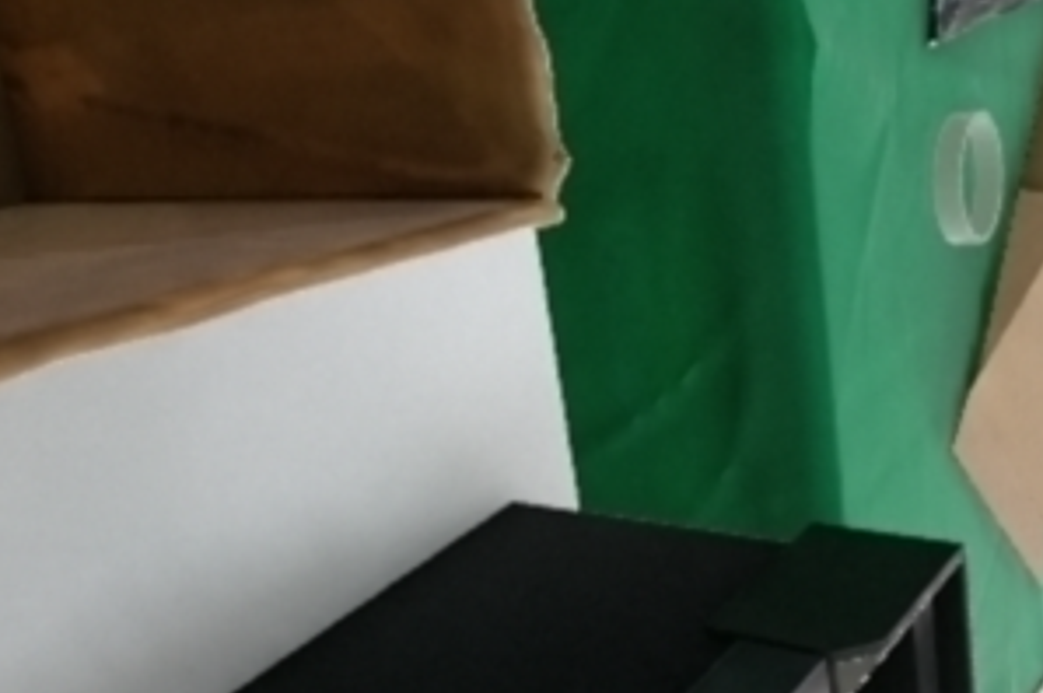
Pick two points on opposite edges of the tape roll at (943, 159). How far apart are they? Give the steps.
Real size ~ 8.5 cm
Opposite edges: (967, 112), (967, 245)
Size in the image = 245 - 112 = 133 px
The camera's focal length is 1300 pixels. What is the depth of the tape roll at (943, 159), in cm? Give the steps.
Distance from the camera = focal length * real size / size in the image = 1300 * 8.5 / 133 = 83.1 cm
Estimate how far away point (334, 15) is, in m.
0.227
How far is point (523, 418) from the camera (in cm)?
47.3
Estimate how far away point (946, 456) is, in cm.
89.4
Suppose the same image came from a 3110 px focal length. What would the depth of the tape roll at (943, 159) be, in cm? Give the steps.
Distance from the camera = focal length * real size / size in the image = 3110 * 8.5 / 133 = 198.8 cm
